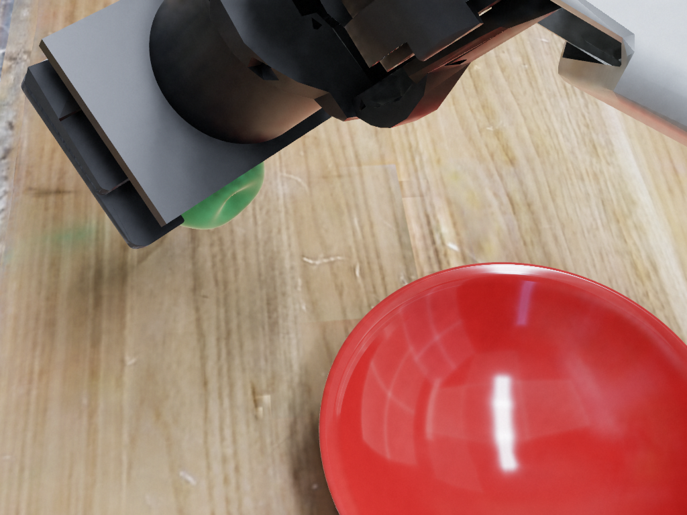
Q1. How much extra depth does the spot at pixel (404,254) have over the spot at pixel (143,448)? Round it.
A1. roughly 7 cm

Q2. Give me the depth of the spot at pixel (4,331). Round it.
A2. roughly 44 cm

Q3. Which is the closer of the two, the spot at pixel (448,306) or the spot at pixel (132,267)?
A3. the spot at pixel (448,306)

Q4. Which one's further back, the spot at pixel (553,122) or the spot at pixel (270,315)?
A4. the spot at pixel (553,122)

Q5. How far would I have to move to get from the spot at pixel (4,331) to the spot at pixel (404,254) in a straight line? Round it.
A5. roughly 20 cm

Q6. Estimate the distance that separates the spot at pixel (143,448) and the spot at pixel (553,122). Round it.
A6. roughly 30 cm

